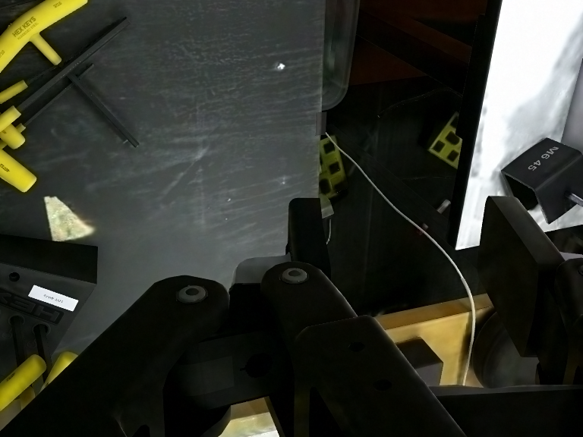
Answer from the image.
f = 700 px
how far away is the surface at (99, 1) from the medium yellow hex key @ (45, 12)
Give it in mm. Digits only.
46
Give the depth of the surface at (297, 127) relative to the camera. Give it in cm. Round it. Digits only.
70
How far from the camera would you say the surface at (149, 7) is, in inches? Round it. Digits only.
23
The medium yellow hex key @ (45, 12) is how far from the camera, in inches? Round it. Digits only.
21
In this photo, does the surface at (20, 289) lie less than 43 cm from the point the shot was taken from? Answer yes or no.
no
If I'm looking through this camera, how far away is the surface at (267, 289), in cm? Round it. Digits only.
12
